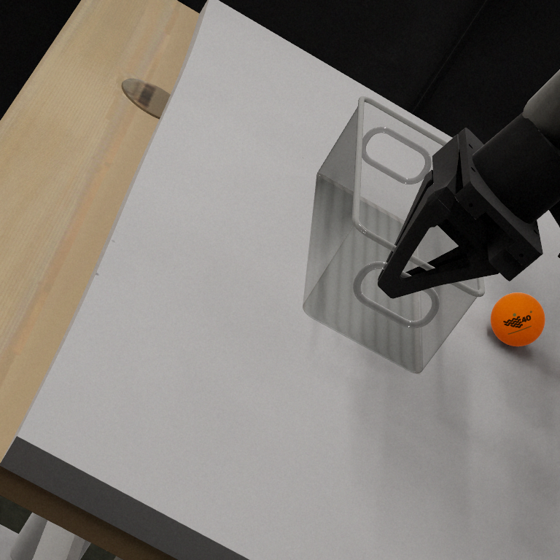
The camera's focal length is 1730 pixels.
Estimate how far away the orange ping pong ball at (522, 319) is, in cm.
125.8
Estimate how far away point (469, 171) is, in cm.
104.1
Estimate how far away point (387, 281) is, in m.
1.101
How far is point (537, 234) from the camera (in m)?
1.064
